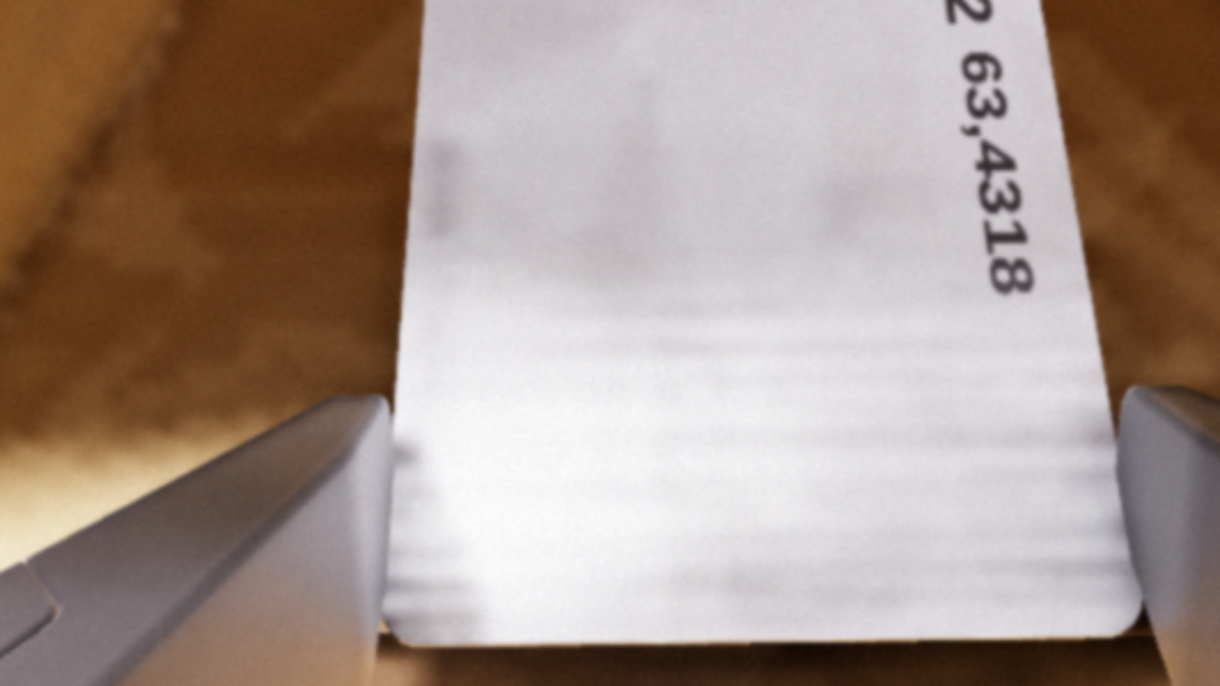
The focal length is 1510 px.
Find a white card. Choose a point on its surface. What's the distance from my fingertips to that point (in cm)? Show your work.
Where the fingertips would meet: pixel (746, 463), depth ≈ 11.1 cm
White card: pixel (714, 411), depth ≈ 11.3 cm
Ahead = object depth - fingertip depth = 11.3 - 11.1 = 0.2 cm
Right of the fingertips ≈ -0.2 cm
Down from the fingertips ≈ -0.3 cm
Straight-line distance = √(ahead² + right² + down²) = √(0.2² + (-0.2)² + (-0.3)²) = 0.4 cm
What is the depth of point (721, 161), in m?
0.12
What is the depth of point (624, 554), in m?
0.11
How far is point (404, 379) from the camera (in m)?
0.11
